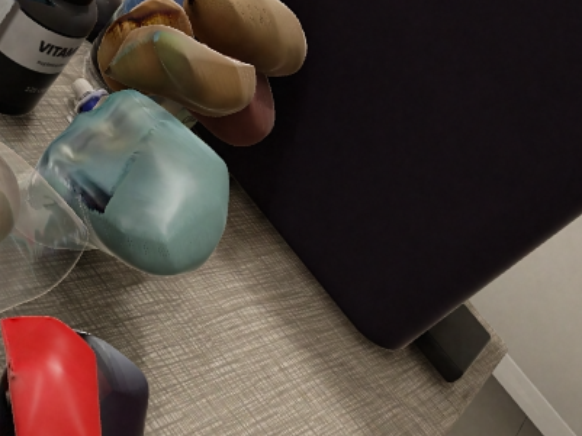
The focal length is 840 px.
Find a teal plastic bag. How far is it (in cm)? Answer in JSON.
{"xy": [169, 231], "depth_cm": 48.7}
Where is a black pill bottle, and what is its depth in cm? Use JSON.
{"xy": [0, 64], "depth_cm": 59.3}
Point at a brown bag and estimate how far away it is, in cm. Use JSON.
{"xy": [227, 52], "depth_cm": 63.0}
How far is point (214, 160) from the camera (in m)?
0.544
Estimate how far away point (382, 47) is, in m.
0.681
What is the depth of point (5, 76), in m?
0.598
